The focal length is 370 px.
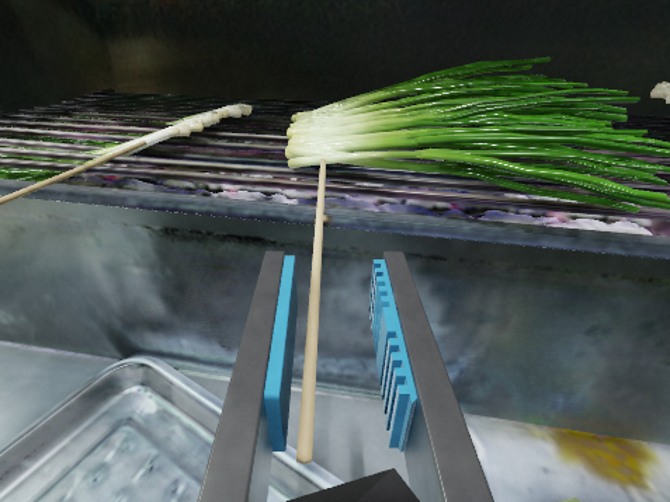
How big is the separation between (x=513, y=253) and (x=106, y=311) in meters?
0.302

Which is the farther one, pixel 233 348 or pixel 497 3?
pixel 497 3

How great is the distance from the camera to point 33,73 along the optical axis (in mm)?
494

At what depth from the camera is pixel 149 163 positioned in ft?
0.798

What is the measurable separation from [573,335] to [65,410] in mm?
358

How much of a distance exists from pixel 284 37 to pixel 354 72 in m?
0.128

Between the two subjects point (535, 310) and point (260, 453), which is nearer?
point (260, 453)

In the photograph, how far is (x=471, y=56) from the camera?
577 millimetres

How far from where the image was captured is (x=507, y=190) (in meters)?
0.219

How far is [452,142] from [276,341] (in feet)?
0.482

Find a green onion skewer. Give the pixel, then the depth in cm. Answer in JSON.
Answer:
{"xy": [315, 138], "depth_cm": 23.1}

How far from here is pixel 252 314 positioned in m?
0.087

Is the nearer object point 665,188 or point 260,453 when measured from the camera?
point 260,453

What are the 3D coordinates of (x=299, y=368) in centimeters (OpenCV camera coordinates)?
(-2.9, 9.3, 29.5)

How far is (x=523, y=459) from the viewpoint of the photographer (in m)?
0.272

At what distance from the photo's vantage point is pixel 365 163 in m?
0.194

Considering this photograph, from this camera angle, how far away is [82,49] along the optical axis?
0.572 meters

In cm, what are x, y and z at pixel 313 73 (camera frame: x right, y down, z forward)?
(-3.8, -30.5, 61.6)
